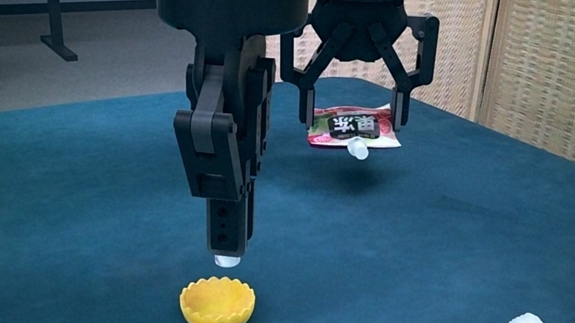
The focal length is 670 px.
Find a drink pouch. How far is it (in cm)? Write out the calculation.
Location: (369, 127)
Edges: (308, 136), (392, 130)
Size in pixels = sqrt((392 - 308)^2 + (136 - 130)^2) = 84 px
Real size ≈ 7.8 cm
Distance = focal length * real size / size in pixels = 670 * 7.8 / 84 = 62.2 cm
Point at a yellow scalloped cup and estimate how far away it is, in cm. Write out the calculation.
Location: (220, 311)
Edges: (180, 305), (253, 305)
Size in pixels = 253 - 180 = 73 px
Real size ≈ 4.5 cm
Distance = focal length * real size / size in pixels = 670 * 4.5 / 73 = 41.3 cm
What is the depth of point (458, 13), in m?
1.173
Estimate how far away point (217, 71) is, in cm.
31.0
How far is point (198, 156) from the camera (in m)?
0.311
